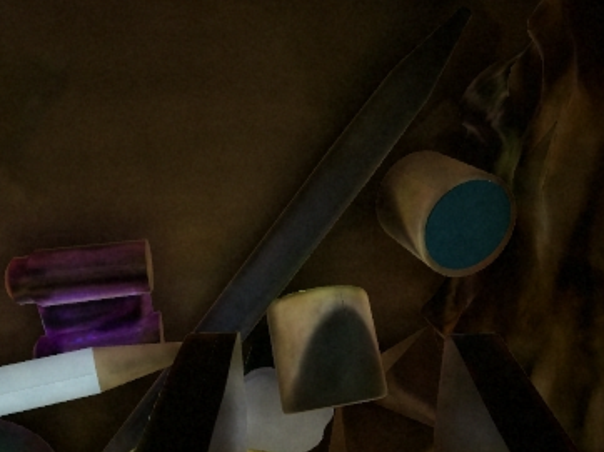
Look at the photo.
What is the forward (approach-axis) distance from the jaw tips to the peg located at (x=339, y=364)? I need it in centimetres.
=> 0.7 centimetres.
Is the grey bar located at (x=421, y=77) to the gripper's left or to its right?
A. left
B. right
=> B. right
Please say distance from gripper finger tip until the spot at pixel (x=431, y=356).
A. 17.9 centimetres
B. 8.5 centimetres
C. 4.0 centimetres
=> C. 4.0 centimetres
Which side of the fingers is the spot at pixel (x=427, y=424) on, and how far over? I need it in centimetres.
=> Right 2.0 centimetres.
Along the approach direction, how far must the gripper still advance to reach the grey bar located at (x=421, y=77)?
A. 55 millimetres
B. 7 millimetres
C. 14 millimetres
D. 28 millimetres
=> D. 28 millimetres
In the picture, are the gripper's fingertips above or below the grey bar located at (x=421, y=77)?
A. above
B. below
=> B. below
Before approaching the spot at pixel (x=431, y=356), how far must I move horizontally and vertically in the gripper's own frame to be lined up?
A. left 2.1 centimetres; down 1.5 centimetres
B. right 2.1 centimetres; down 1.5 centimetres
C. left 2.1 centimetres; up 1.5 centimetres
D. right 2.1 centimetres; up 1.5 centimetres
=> B. right 2.1 centimetres; down 1.5 centimetres
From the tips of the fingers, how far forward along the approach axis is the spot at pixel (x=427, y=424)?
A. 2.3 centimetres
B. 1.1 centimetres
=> A. 2.3 centimetres
